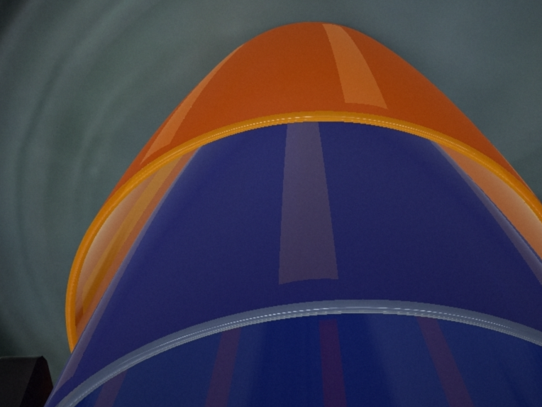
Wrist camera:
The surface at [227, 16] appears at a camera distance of 168 mm.
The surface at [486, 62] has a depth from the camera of 173 mm.
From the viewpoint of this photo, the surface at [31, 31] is 170 mm away.
